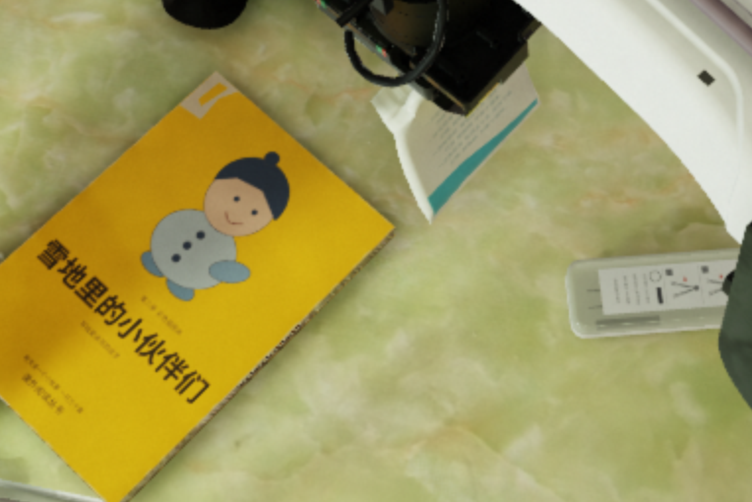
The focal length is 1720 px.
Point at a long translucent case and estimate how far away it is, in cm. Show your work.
Pixel: (642, 294)
Edge pixels: (651, 254), (657, 332)
Apparent size = sqrt((657 - 651)^2 + (332 - 254)^2) = 78 px
Real size ≈ 4.3 cm
Depth = focal length * real size / apparent size = 1720 * 4.3 / 78 = 94.8 cm
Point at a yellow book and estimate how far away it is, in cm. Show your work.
Pixel: (227, 217)
Edge pixels: (22, 421), (300, 143)
Apparent size = sqrt((300 - 22)^2 + (421 - 143)^2) = 393 px
Real size ≈ 21.0 cm
Depth = focal length * real size / apparent size = 1720 * 21.0 / 393 = 91.9 cm
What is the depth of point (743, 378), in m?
0.60
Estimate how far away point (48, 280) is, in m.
0.93
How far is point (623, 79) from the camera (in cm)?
58.6
